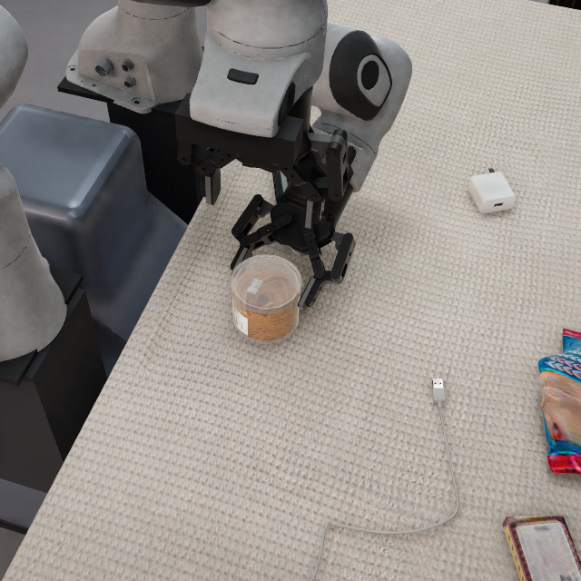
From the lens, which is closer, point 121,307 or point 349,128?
point 349,128

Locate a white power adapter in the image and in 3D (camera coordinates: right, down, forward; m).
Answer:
(501,194), at (0.288, -0.131, 1.192)

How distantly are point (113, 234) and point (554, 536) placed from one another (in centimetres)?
71.7

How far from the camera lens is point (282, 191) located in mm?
1203

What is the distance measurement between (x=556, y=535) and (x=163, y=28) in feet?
2.78

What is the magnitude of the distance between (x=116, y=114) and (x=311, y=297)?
53.4cm

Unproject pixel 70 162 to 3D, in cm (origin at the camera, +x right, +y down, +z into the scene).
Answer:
(-30.4, -17.7, 120.5)

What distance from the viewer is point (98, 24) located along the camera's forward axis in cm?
131.4

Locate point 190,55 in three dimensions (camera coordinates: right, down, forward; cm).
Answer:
(-15.0, -35.0, 130.3)

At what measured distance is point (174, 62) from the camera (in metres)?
1.29

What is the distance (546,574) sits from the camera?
86.7 centimetres

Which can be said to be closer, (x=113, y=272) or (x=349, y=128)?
(x=349, y=128)

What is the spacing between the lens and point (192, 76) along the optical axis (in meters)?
1.32

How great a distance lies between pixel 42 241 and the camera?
119.4 cm

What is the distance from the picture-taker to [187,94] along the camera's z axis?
25.38 inches

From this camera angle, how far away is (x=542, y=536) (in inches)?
35.09

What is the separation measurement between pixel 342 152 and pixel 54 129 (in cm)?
66.6
